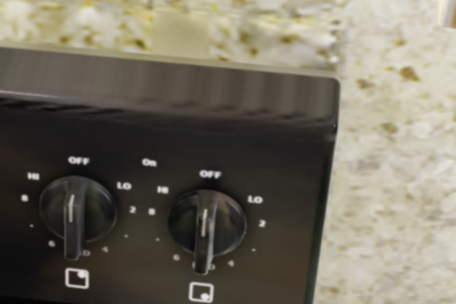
the burner knob at pixel (192, 221) breadth (centimetres): 4.2
distance camera to the burner knob at pixel (192, 221) (centimetres): 73.2
